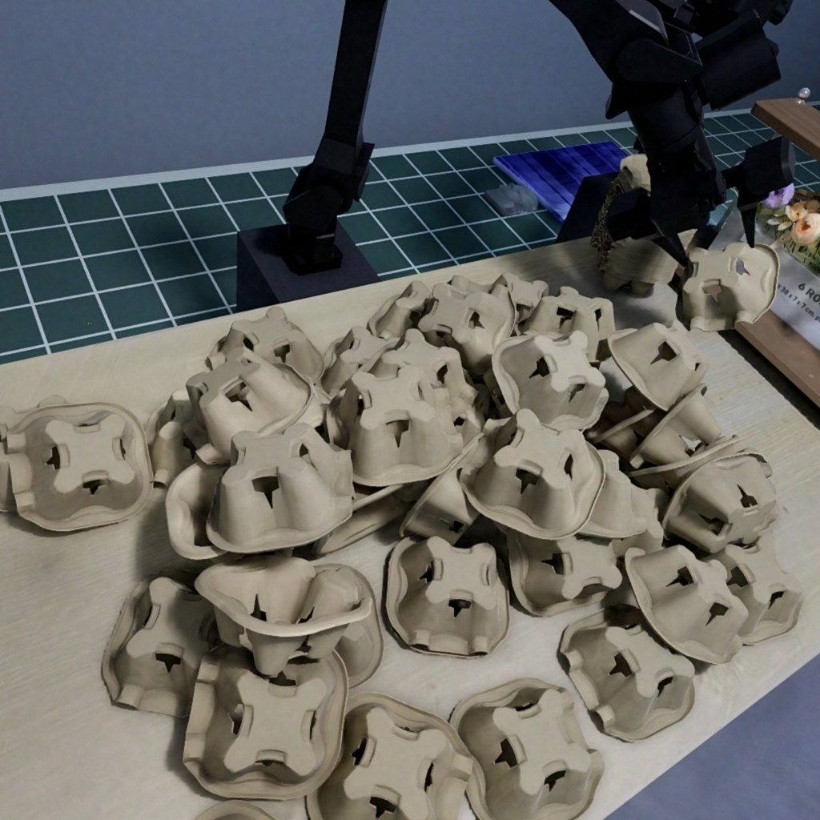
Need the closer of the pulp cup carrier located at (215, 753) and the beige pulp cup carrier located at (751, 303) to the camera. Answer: pulp cup carrier
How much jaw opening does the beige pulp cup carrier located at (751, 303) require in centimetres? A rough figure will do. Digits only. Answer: 11
